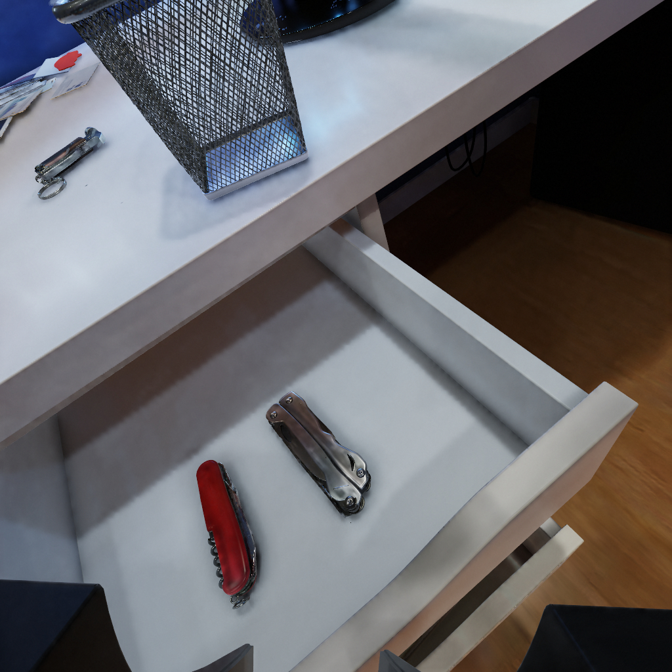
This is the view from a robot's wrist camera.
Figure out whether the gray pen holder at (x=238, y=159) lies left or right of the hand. left
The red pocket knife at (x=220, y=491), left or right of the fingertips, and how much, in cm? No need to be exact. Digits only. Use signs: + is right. -7
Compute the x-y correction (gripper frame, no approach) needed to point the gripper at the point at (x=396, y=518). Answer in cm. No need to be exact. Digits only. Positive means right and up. (4, -4)
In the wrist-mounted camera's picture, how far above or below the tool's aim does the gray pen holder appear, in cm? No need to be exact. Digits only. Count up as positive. 19
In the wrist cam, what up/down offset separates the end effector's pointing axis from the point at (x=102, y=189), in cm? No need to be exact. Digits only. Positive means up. 17
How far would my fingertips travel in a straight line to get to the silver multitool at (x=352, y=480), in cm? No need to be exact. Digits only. 13
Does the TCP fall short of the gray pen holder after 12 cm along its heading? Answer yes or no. yes
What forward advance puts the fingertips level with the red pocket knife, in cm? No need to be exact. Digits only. 14
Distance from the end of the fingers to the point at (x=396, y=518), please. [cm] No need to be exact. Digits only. 13
